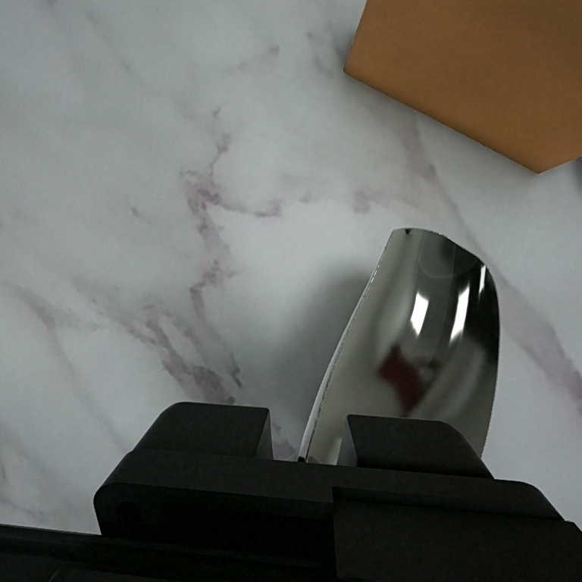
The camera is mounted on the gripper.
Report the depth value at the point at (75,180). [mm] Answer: 173 mm.
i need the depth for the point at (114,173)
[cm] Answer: 17.5 cm.
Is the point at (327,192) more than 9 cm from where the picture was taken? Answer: Yes.
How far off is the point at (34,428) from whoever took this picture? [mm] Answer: 175 mm.
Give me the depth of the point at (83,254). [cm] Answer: 17.5 cm.
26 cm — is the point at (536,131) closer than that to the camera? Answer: Yes.
